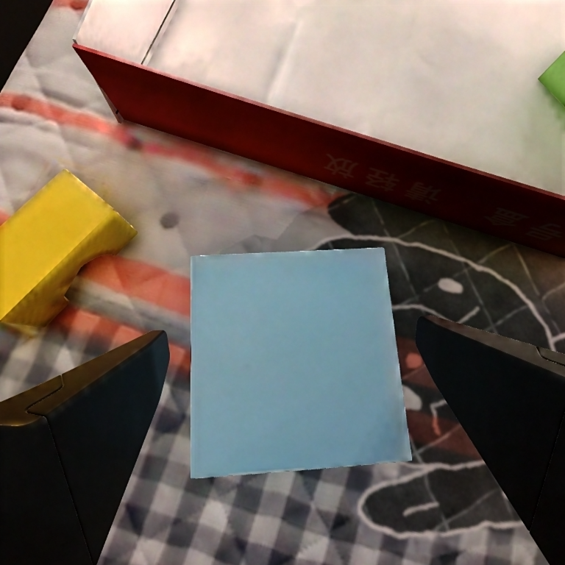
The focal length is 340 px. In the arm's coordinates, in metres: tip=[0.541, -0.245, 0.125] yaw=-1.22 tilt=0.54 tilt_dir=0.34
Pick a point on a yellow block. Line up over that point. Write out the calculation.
Yellow block: at (27, 271)
Where the gripper would land: (287, 343)
Error right in the picture ≈ -0.099 m
Error up in the picture ≈ 0.032 m
Picture right, in the arm's axes = (cos(yaw), sin(yaw)) = (cos(-1.22), sin(-1.22)) = (0.344, -0.939)
Picture up, in the arm's axes = (-sin(yaw), cos(yaw)) = (0.939, 0.344)
Move = error right × picture right + error up × picture up = -0.099 × (0.344, -0.939) + 0.032 × (0.939, 0.344) = (-0.004, 0.104) m
Goal = tip + move = (0.541, -0.245) + (-0.004, 0.104) = (0.537, -0.141) m
Distance to move = √((-0.004)² + 0.104²) = 0.104 m
Already lined up (within 0.02 m)? 0.104 ≥ 0.02, so no
